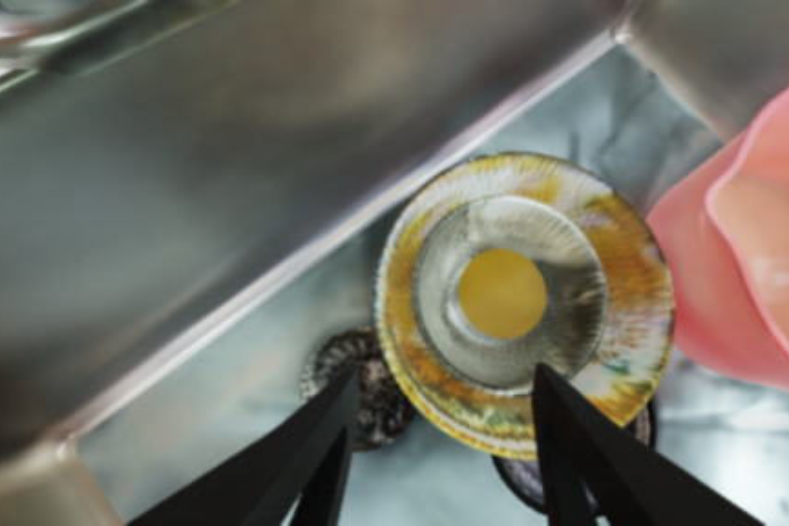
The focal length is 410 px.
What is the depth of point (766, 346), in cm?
19.4
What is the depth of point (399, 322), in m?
0.24
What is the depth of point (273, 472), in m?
0.06
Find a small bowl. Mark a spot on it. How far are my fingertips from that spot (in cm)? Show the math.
Where the fingertips would meet: at (446, 382), depth ~ 11.4 cm
Small bowl: at (547, 298), depth ~ 27.5 cm
Ahead = object depth - fingertip depth = 27.5 - 11.4 = 16.1 cm
Right of the fingertips ~ 6.5 cm
Down from the fingertips ~ -0.9 cm
Total distance = sqrt(ahead**2 + right**2 + down**2) = sqrt(16.1**2 + 6.5**2 + (-0.9)**2) = 17.4 cm
